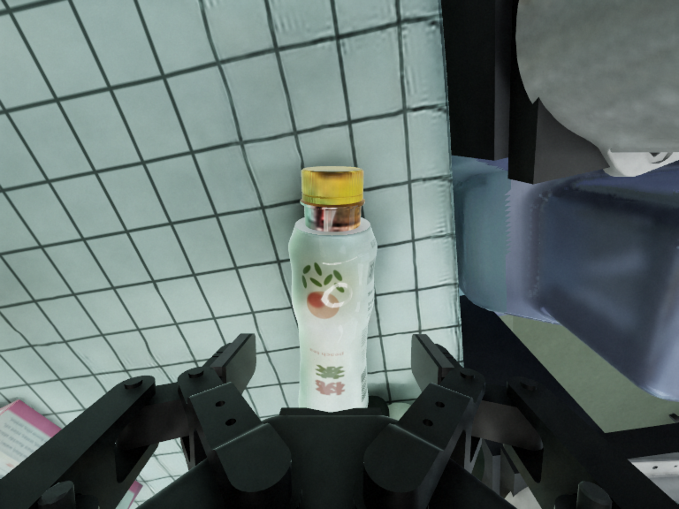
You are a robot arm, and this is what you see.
> Compute the depth of pixel (527, 457) in camera coordinates. Report lengths in centimetres.
8.5 centimeters
> What distance is there between pixel (350, 216) and the bottle at (333, 272) (centimetres)?
3.5 centimeters
> How far away from the viewer does the bottle at (333, 272) sit (centimetres)?
15.5 centimeters
> What distance separates pixel (141, 162) from pixel (46, 327) (centimetres)?
19.4 centimeters
> Figure out whether pixel (46, 327) or pixel (161, 180) is nearer the camera.
pixel (161, 180)
> Does the gap between the lens and pixel (610, 291) exceed 60 centimeters? Write 1 for yes and 0 for no.
0
> Which sits further from the lens, pixel (141, 162) or pixel (350, 216)?
pixel (141, 162)
